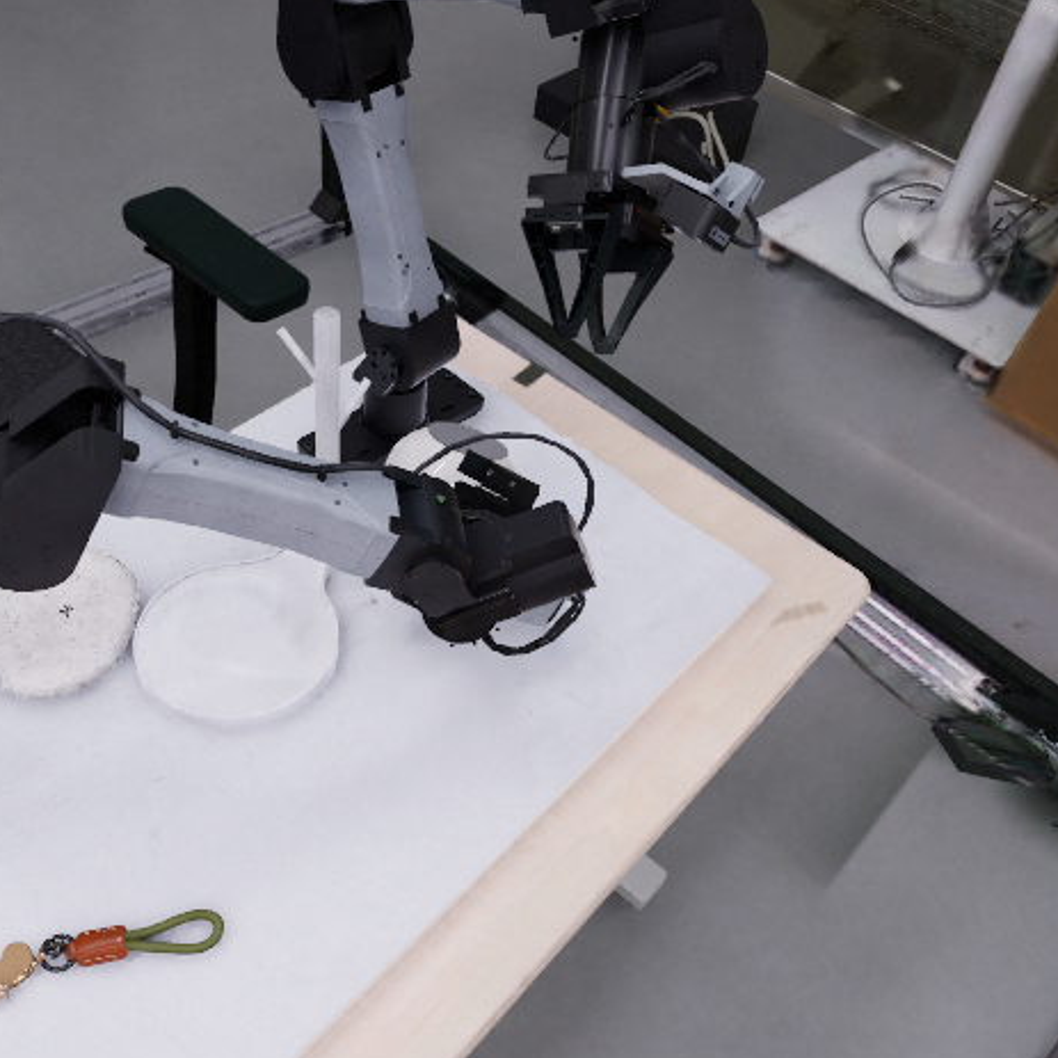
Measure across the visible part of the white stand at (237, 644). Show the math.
True size ≈ 16.9 cm
Edge pixels: (137, 668), (337, 621)
Size in pixels = √((337 − 137)² + (668 − 621)²) = 205 px
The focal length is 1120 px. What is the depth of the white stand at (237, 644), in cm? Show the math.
Distance = focal length × true size ÷ size in pixels = 1120 × 16.9 ÷ 205 = 92.3 cm
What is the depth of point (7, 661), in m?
0.891
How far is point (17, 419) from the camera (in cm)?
67.2
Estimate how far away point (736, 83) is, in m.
0.696
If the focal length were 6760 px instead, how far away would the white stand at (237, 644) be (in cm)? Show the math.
Distance = focal length × true size ÷ size in pixels = 6760 × 16.9 ÷ 205 = 557.3 cm
